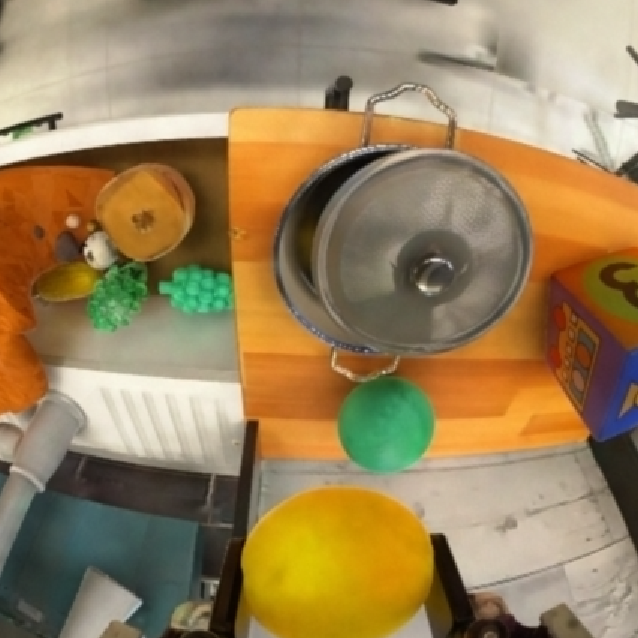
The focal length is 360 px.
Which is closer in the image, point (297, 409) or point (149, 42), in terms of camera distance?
point (297, 409)

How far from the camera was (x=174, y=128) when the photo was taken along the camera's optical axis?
15.2cm

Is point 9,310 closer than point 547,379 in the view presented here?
Yes

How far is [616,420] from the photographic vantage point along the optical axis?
0.148 meters

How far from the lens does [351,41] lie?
0.542 metres

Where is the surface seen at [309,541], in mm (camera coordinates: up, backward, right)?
(-57, -81, -2)

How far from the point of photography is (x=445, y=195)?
0.129 meters

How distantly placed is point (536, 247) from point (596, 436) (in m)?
0.117

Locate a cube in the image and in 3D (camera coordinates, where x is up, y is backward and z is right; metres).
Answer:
[601, 319], at (0.000, -0.142, 0.141)

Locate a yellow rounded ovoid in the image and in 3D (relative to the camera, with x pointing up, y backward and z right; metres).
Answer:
[369,584], at (-0.067, -0.074, 0.013)

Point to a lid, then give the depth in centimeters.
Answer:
(427, 210), 13.2 centimeters

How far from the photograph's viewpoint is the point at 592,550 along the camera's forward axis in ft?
0.644

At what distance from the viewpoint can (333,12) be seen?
19.98 inches

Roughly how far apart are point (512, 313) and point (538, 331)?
3.0 centimetres

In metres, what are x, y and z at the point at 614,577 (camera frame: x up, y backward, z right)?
(-0.211, -0.171, 0.246)

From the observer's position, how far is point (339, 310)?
162 mm

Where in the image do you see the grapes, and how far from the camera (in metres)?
(205, 288), 0.273 metres

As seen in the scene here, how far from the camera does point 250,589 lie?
80 mm

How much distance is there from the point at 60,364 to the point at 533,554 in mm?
393

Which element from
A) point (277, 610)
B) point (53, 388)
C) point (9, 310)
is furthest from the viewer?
point (53, 388)

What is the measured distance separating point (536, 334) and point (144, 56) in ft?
2.605
